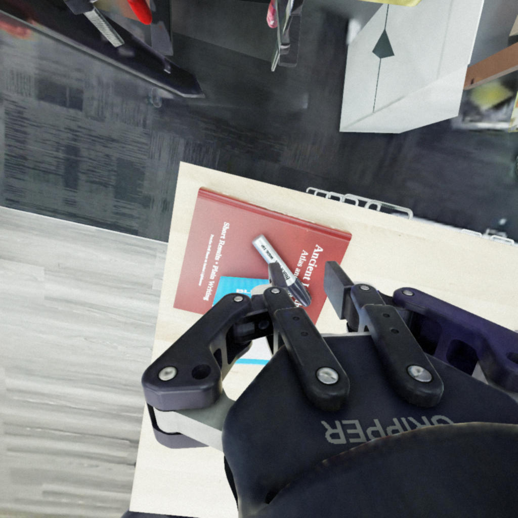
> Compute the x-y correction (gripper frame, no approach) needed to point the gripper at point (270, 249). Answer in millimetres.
The sideways and vertical offset from the gripper's axis to point (270, 249) is 5 mm to the left and 54 mm down.
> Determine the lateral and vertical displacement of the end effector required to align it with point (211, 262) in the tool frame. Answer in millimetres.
Move 96 mm to the left and 79 mm down.
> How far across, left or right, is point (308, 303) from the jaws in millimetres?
Best guess: 58 mm to the right.
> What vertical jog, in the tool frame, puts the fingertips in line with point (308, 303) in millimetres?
Around 145 mm down, I think.
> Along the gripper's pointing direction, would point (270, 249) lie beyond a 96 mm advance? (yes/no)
Yes
